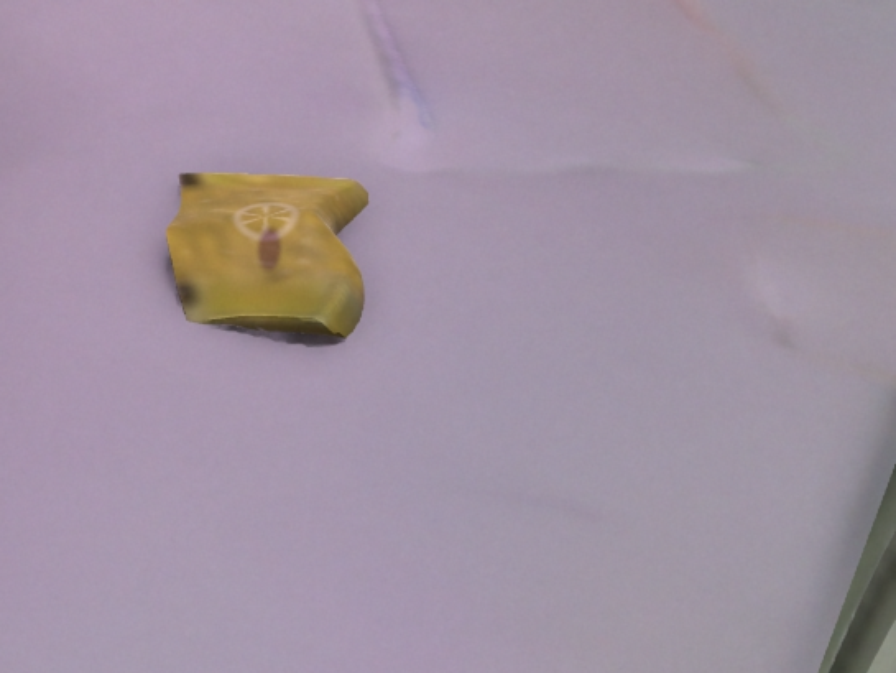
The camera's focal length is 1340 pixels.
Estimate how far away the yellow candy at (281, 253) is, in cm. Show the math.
Physical size ≈ 3.6 cm
Edge pixels: (167, 247), (353, 258)
Apparent size = √((353 - 167)² + (258 - 247)²) = 186 px
Distance = focal length · physical size / apparent size = 1340 · 3.6 / 186 = 25.9 cm
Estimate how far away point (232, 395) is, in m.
0.235
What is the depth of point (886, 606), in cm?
71.0
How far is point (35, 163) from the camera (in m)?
0.292
